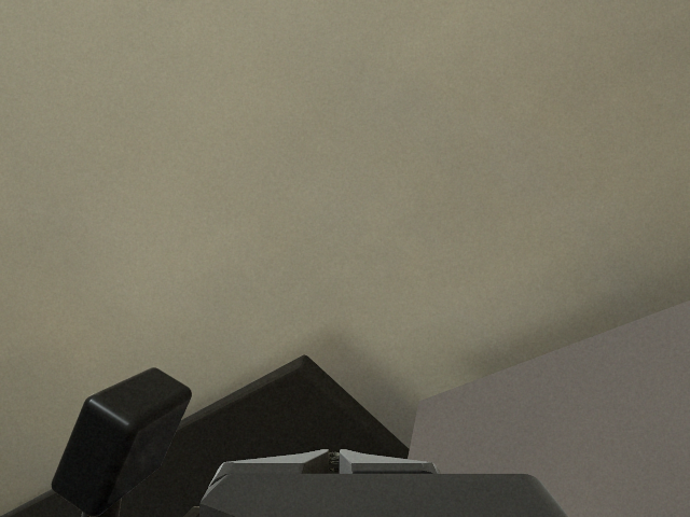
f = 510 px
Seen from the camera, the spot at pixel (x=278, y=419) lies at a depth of 69.7 centimetres.
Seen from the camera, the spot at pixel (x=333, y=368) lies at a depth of 73.6 centimetres.
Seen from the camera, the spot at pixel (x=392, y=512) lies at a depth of 9.7 centimetres.
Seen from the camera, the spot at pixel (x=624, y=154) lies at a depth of 47.5 centimetres.
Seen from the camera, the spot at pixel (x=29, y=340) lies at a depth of 88.1 centimetres.
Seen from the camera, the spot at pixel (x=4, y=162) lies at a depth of 66.4 centimetres.
